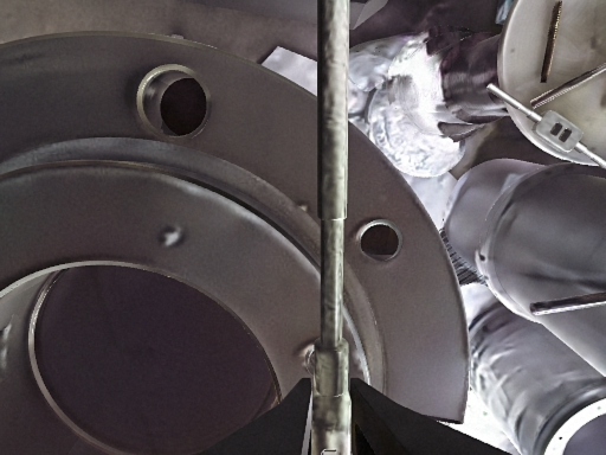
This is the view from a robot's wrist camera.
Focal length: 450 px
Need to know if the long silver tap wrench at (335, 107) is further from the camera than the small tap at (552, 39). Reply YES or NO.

NO

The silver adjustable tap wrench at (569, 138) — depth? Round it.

18in

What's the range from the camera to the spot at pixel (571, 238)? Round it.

25in

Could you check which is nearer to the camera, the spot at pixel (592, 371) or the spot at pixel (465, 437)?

the spot at pixel (465, 437)

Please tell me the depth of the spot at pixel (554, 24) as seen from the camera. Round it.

18in

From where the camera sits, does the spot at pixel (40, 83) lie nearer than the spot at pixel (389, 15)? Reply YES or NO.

YES

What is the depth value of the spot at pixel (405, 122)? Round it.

40in

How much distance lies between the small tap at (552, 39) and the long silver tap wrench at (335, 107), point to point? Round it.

17in

